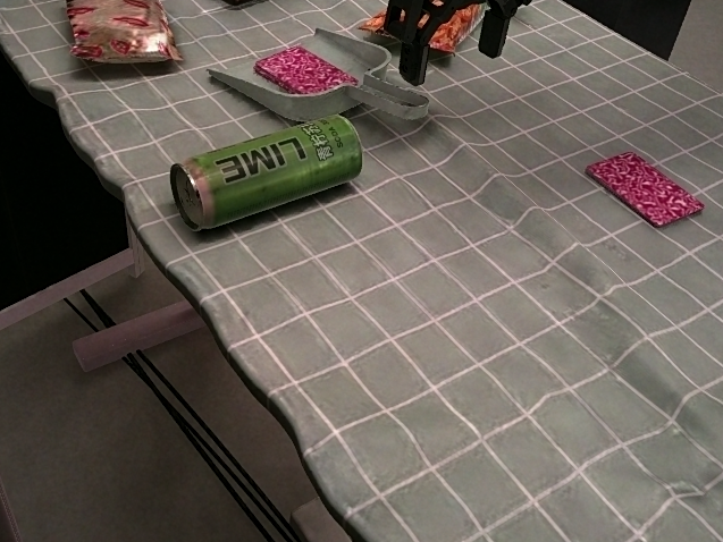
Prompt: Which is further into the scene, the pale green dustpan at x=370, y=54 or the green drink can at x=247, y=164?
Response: the pale green dustpan

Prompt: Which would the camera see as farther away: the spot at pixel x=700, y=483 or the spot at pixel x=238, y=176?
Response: the spot at pixel x=238, y=176

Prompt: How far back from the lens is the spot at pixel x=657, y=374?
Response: roughly 21.9 inches

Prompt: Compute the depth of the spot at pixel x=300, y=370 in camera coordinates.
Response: roughly 21.3 inches

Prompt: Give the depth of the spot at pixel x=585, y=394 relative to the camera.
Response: roughly 21.7 inches

